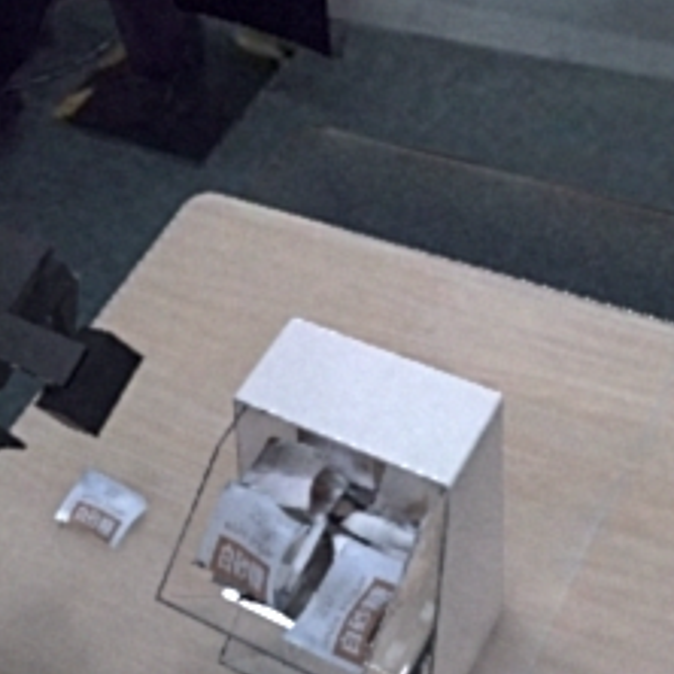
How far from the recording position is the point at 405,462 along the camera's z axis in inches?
23.79

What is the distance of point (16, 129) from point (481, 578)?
6.199ft

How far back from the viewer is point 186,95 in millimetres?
2343

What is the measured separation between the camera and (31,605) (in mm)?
862

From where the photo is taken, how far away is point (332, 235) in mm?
1062

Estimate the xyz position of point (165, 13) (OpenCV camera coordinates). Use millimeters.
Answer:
(-336, -632, 2301)

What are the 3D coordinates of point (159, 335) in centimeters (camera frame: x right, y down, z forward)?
(-15.5, -0.1, 101.3)

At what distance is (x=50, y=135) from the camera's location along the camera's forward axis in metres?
2.341

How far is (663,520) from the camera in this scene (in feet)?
2.751

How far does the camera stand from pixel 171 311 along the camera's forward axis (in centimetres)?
102.9

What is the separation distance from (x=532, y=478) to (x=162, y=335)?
0.348 meters

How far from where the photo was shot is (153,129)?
229.2cm

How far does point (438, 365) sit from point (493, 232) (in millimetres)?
1103

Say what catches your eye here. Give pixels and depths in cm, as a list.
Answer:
- sachet (247, 538): 64.2 cm
- white organizer (399, 405): 62.8 cm
